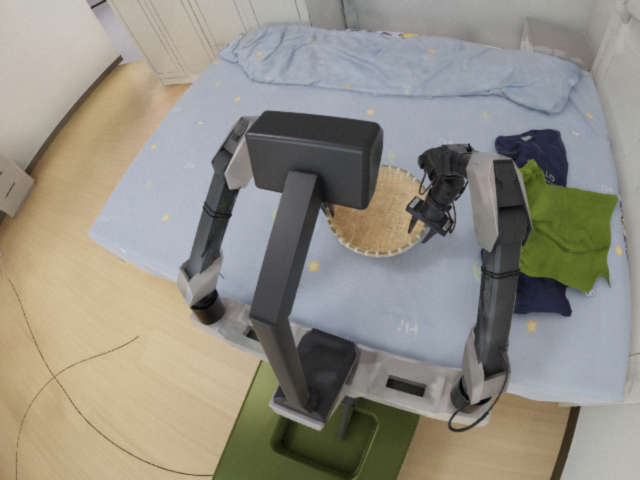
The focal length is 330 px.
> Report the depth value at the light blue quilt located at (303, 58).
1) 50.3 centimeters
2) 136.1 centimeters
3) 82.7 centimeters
2)
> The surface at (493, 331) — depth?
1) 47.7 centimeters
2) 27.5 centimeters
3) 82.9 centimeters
1)
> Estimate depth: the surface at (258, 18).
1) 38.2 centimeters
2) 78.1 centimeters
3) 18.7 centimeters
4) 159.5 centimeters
4)
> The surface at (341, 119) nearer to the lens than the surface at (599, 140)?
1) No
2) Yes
2)
